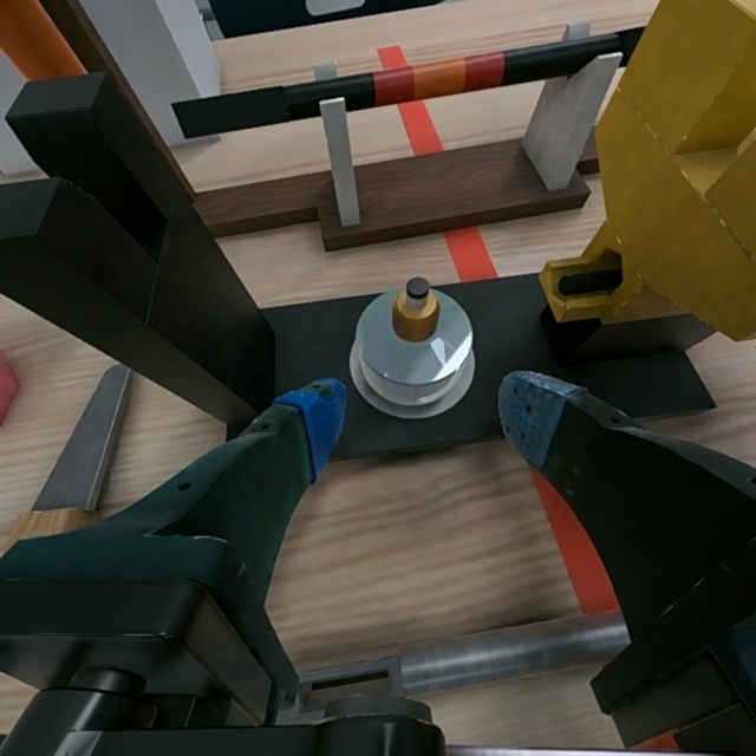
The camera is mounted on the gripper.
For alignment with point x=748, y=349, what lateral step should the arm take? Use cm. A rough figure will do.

Roughly 15 centimeters right.

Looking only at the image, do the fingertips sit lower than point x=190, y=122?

Yes.

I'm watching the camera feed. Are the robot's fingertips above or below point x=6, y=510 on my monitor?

In the photo, the robot's fingertips are above point x=6, y=510.

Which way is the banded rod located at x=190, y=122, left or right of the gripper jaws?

For the banded rod located at x=190, y=122, it's left.

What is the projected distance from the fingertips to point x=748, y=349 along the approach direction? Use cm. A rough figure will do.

3 centimeters more.

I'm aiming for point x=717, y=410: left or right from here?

Pretty sure it's right.

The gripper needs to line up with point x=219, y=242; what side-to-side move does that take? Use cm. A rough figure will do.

11 centimeters left, approximately.

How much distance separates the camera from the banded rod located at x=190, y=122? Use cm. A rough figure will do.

14 centimeters or so.

